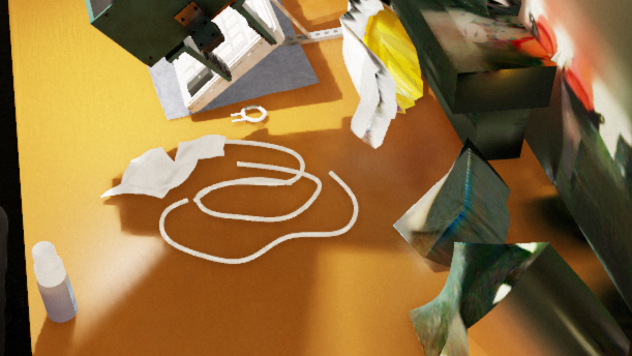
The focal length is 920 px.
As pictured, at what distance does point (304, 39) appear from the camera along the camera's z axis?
1215mm

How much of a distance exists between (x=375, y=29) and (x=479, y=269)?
1.328ft

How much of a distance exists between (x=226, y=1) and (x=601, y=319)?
1.550 ft

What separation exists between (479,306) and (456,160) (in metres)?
0.243

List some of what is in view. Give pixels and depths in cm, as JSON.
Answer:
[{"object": "crumpled white yellow packet", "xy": [394, 87], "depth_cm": 101.9}, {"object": "crumpled white tissue", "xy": [149, 180], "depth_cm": 103.1}, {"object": "long black box", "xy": [465, 43], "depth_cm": 98.7}, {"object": "small angular block", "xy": [472, 195], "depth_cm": 95.5}]

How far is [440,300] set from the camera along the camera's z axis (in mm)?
867

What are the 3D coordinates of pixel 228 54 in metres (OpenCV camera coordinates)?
(-0.102, -0.143, 1.069)

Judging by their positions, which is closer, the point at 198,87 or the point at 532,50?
the point at 532,50

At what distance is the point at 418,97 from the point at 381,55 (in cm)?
6.9

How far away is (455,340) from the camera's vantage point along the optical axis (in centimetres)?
83.0

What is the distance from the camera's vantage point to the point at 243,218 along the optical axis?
98.2 cm

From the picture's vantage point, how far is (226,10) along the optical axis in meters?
1.113

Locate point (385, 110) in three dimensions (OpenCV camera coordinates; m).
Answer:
(0.076, -0.074, 1.020)

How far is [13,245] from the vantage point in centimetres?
197.4

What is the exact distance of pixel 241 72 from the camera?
108.4cm

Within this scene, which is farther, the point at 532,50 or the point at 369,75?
the point at 369,75

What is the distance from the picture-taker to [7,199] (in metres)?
2.076
